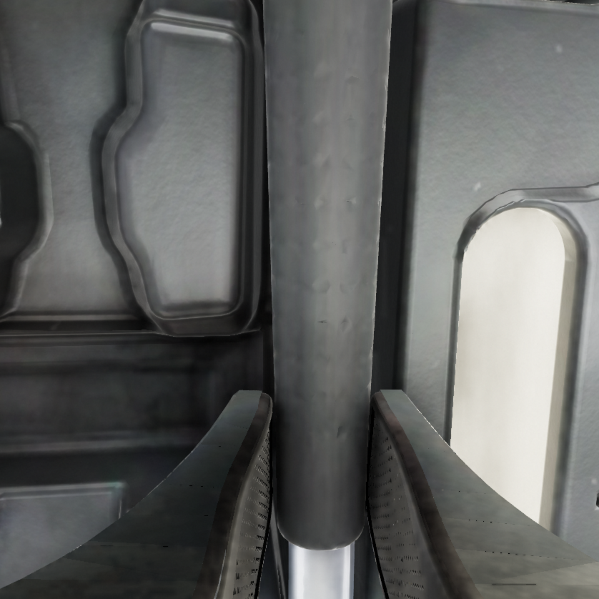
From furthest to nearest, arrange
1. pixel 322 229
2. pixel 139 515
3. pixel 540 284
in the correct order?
pixel 540 284, pixel 322 229, pixel 139 515

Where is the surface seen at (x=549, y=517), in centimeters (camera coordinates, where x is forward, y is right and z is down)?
(13.4, 5.1, 4.4)

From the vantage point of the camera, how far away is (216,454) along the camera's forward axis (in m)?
0.09

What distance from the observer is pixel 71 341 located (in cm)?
13.2

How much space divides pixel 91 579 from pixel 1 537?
76mm

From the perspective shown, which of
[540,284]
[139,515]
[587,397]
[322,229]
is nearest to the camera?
[139,515]

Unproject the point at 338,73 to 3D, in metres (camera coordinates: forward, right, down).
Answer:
(0.098, 0.006, -0.033)

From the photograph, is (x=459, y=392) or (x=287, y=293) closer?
(x=287, y=293)

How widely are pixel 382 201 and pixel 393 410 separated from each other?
0.04 m

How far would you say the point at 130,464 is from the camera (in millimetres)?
133

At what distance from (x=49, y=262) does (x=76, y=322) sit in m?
0.01

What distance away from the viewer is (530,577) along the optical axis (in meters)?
0.07

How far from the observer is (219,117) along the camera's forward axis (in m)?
0.11

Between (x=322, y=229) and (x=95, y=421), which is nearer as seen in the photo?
(x=322, y=229)

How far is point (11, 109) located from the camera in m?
0.12

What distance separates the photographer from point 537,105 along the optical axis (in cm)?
11.5

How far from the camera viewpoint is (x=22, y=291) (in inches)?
5.07

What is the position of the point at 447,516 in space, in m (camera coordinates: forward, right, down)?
(0.081, 0.018, 0.026)

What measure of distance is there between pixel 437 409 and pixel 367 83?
0.06 metres

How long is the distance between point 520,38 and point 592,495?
0.286 feet

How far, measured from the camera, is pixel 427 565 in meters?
0.08

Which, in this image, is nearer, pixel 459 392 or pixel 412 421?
pixel 412 421

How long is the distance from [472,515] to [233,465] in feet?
0.10
